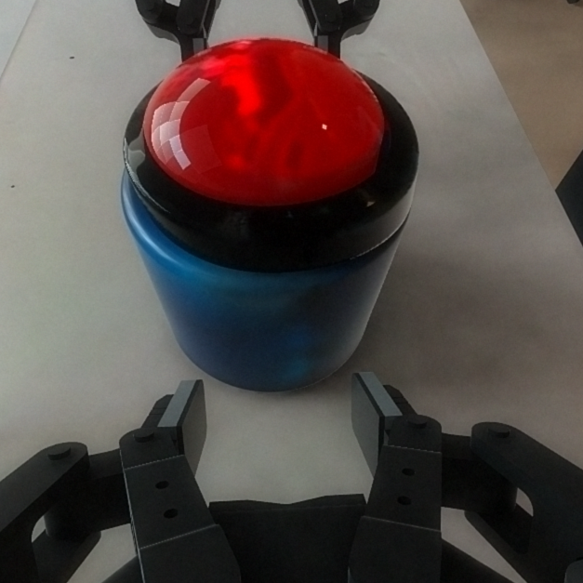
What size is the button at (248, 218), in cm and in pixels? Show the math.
True size: about 13.0 cm
Opposite edges: (192, 362), (316, 47)
Size in pixels = sqrt((316 - 192)^2 + (362 - 47)^2) = 339 px
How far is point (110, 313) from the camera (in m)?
0.23
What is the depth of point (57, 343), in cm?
22.4
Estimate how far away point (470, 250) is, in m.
0.26
